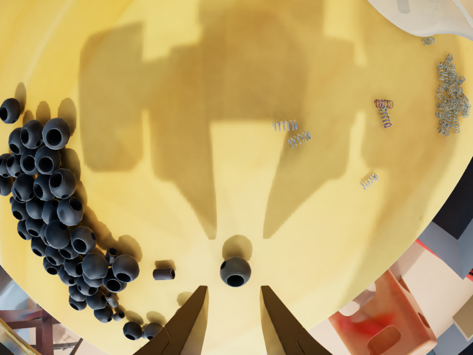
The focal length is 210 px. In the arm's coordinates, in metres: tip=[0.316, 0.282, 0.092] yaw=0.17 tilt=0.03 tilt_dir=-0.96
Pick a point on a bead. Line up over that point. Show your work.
Bead: pixel (240, 274)
Going straight down, the gripper lands at: (234, 267)
Error right in the picture ≈ 0.003 m
Error up in the picture ≈ 0.007 m, after correcting for the viewing angle (in raw pixels, the point is below the landing spot)
Picture right, in the arm's axes = (cos(yaw), sin(yaw)) = (cos(0.17), sin(0.17)) = (0.986, 0.169)
Picture up, in the arm's axes = (-sin(yaw), cos(yaw)) = (-0.169, 0.986)
Move = error right * picture right + error up * picture up = 0.003 * (0.986, 0.169) + 0.007 * (-0.169, 0.986) = (0.002, 0.007) m
Target = tip + move = (0.316, 0.282) + (0.002, 0.007) = (0.318, 0.289) m
Length of the move = sqrt(0.002^2 + 0.007^2) = 0.007 m
Lined up before the move (within 0.02 m)? 0.007 < 0.02, so yes
